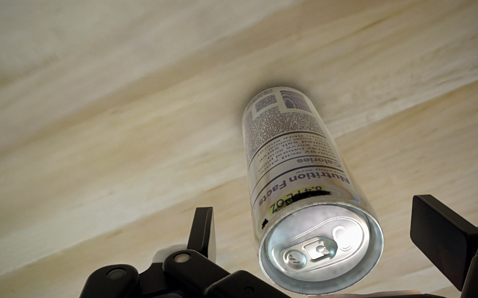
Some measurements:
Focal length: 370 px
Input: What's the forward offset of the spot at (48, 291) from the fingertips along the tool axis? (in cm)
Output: 14.2 cm
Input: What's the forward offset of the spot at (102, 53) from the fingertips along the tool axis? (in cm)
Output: 9.5 cm
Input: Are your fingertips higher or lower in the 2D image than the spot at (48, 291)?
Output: higher
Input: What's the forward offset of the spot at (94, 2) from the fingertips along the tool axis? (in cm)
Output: 8.8 cm
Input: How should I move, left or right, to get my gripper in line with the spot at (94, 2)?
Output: left
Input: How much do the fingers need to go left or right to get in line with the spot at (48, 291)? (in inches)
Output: 8.0 in left
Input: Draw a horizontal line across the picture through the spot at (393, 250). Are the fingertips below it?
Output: no
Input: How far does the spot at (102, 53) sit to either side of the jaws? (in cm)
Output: 11.8 cm left
